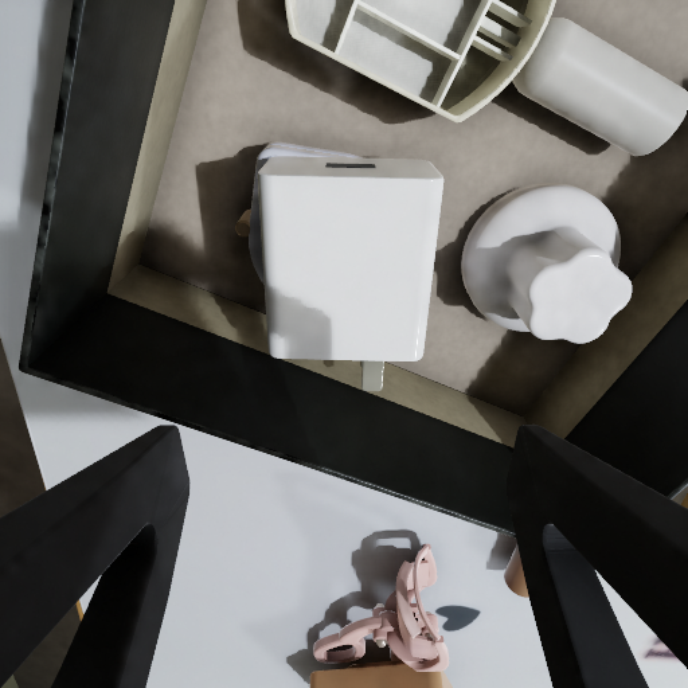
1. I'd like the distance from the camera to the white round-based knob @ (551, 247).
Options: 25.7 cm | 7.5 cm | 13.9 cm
13.9 cm
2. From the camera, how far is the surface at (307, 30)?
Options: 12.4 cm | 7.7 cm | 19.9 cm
12.4 cm
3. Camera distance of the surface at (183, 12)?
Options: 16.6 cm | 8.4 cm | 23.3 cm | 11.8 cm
11.8 cm
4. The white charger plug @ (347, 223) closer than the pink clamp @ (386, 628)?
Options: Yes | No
Yes
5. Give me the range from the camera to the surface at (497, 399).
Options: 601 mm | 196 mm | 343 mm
196 mm
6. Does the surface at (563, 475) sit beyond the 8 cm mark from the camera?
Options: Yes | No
No
